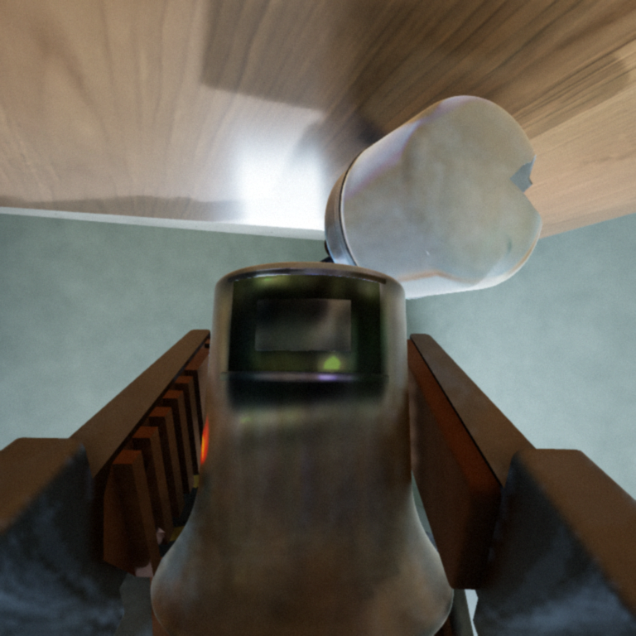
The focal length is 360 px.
How far is the point at (47,627) from where the picture was taken in m?
0.029 metres
distance the point at (542,16) and the white led bulb at (473,154)
Report lengths in m.
0.053 metres
Which is closer: the point at (360,188), the white led bulb at (473,154)?
The white led bulb at (473,154)
